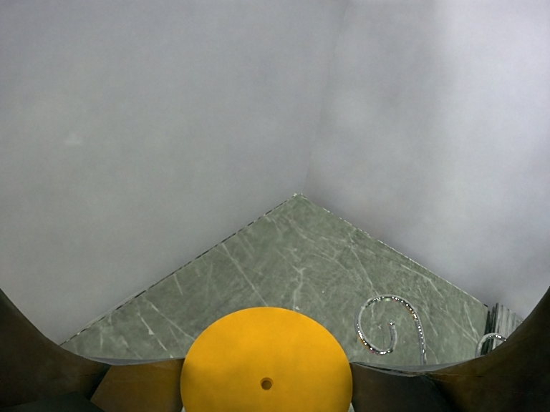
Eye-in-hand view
What is the direct line distance between the silver wine glass rack @ (421, 338) and the surface at (189, 384)? Use centimeters. Tell me briefly.
=> 15.7 centimetres
Ranking the surface at (409, 295) and the silver wine glass rack @ (421, 338) by distance from the camera, which comes out farther? Tell me briefly.
=> The surface at (409, 295), by depth.
Does the surface at (199, 267) lie farther from the camera than the surface at (189, 384)? Write 1 for yes and 0 for no.
=> 1
How far from the surface at (208, 287) is the surface at (230, 243)? Use centimeters. Tell me briefly.
=> They're about 14.7 centimetres apart.
closer one? the surface at (230, 243) / the surface at (282, 355)
Tell me briefly.
=> The surface at (282, 355) is in front.
Estimate depth: the surface at (363, 243). Use centimeters. Tell me briefly.
=> The camera is 72.0 centimetres from the surface at (363, 243).
depth from camera for the surface at (208, 287)
Use centimeters. Tell me briefly.
=> It's roughly 55.1 centimetres from the lens.
Estimate the true distance between the surface at (199, 267) and the surface at (282, 355). Use centimeters. Tell me briefly.
=> 52.3 centimetres or so.
